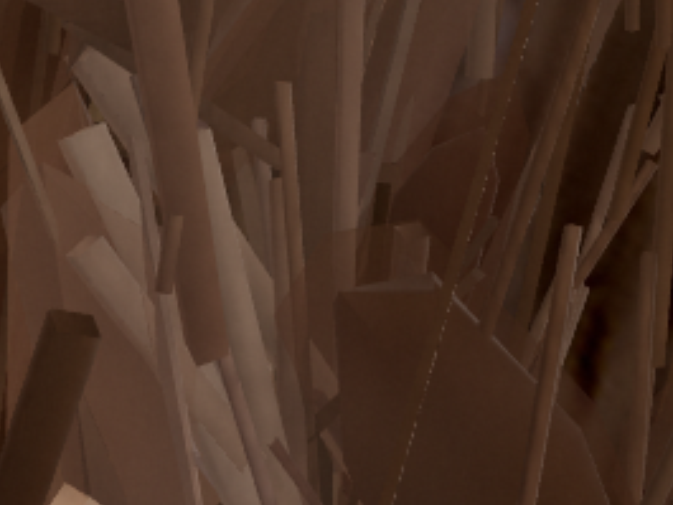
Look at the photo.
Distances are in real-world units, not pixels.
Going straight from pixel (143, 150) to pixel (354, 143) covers 1.4 centimetres.
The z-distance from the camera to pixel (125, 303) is 6.2 centimetres.
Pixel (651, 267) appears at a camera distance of 9.6 centimetres.
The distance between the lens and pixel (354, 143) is 7.4 centimetres.
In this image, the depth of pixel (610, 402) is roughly 10.6 centimetres.
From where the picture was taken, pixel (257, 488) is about 6.3 centimetres away.
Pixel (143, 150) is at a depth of 6.3 centimetres.
